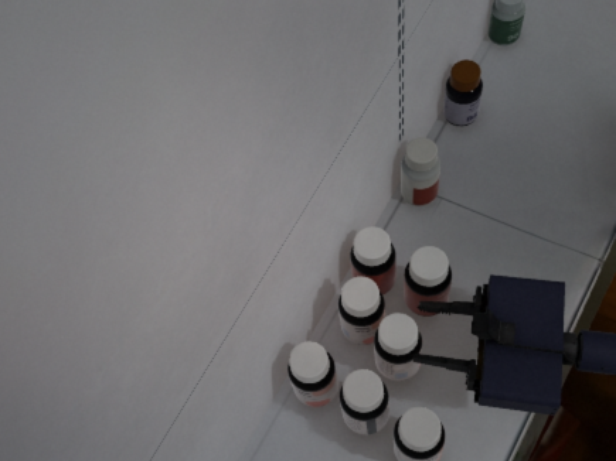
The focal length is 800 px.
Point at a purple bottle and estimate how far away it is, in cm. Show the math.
Position in the image: (462, 115)
Opposite edges: (444, 100), (479, 102)
Apparent size = √((479 − 444)² + (102 − 100)²) = 35 px
Physical size ≈ 4.9 cm
Depth = focal length × physical size ÷ apparent size = 800 × 4.9 ÷ 35 = 112.0 cm
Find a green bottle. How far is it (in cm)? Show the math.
Position in the image: (503, 33)
Opposite edges: (488, 21), (522, 25)
Apparent size = √((522 − 488)² + (25 − 21)²) = 34 px
Physical size ≈ 5.0 cm
Depth = focal length × physical size ÷ apparent size = 800 × 5.0 ÷ 34 = 117.6 cm
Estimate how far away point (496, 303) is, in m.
0.920
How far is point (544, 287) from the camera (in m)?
0.918
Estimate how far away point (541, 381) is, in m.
0.874
